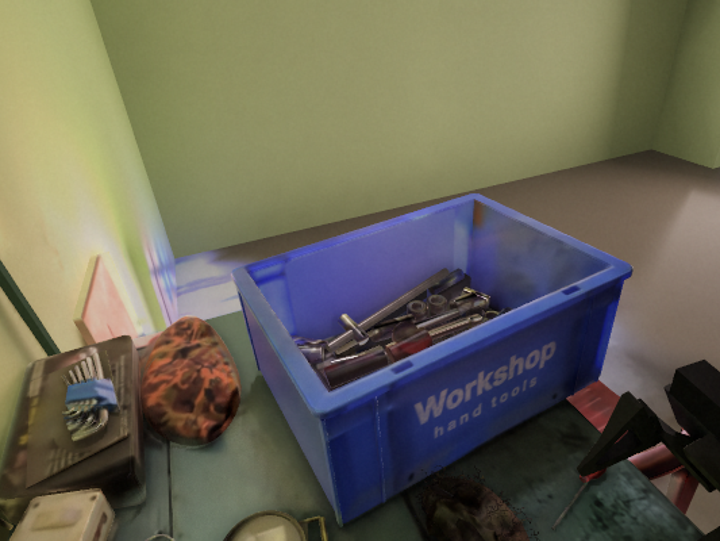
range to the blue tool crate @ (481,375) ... 466 millimetres.
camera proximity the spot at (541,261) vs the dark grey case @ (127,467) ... The dark grey case @ (127,467).
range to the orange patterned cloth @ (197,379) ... 612 millimetres.
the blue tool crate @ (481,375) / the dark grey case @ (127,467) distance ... 371 millimetres.
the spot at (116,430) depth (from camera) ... 531 millimetres.
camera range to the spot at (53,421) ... 551 millimetres.
